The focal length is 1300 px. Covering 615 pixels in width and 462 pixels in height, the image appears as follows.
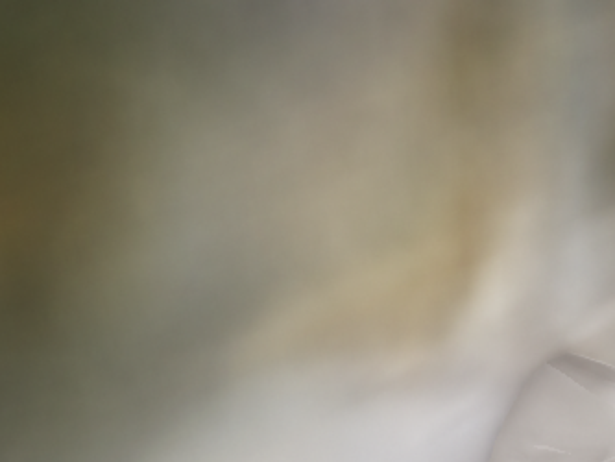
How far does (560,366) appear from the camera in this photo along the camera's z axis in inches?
22.66

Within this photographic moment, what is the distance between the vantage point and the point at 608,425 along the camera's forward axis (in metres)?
0.54

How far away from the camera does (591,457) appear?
54.6 cm

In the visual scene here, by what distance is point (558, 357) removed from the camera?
1.916 ft

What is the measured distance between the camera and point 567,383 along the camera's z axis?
56.6 centimetres
